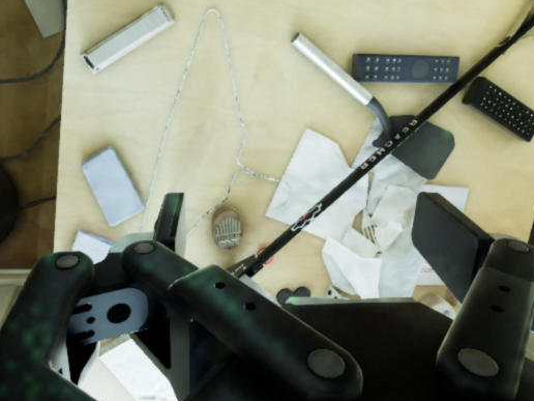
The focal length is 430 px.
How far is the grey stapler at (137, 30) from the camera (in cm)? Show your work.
True size ≈ 13.7 cm
Edge pixels: (85, 64), (169, 11)
Size in pixels = √((169 - 85)² + (64 - 11)²) = 99 px
Distance = focal length × true size / size in pixels = 430 × 13.7 / 99 = 59.5 cm
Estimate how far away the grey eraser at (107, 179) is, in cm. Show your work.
True size ≈ 10.8 cm
Edge pixels: (94, 154), (128, 217)
Size in pixels = √((128 - 94)² + (217 - 154)²) = 72 px
Distance = focal length × true size / size in pixels = 430 × 10.8 / 72 = 64.5 cm
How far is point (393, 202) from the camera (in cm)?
75.0
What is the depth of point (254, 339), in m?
0.076
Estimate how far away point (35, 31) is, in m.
1.256
